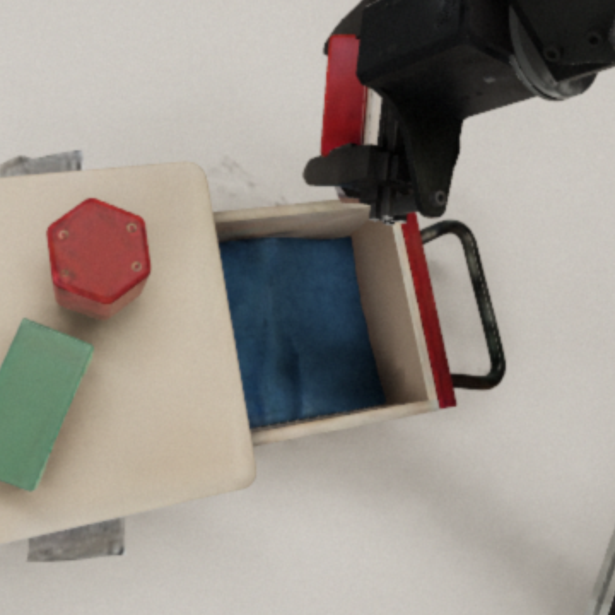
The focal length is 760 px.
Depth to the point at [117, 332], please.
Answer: About 32.6 centimetres.
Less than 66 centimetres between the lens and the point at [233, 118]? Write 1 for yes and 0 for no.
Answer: 1
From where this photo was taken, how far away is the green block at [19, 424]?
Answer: About 28.0 centimetres.
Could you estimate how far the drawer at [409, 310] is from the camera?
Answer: About 38.7 centimetres.
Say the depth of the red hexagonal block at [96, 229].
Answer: About 28.9 centimetres.
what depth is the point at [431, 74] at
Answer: About 23.7 centimetres.
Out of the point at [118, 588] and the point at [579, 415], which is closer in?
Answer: The point at [118, 588].
